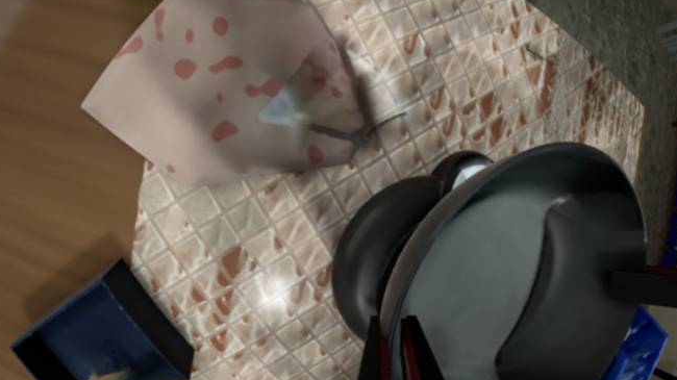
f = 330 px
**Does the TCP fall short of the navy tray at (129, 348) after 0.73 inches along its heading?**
Yes

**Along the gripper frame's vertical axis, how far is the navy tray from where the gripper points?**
2.2 inches down

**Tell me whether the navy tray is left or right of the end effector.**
Left

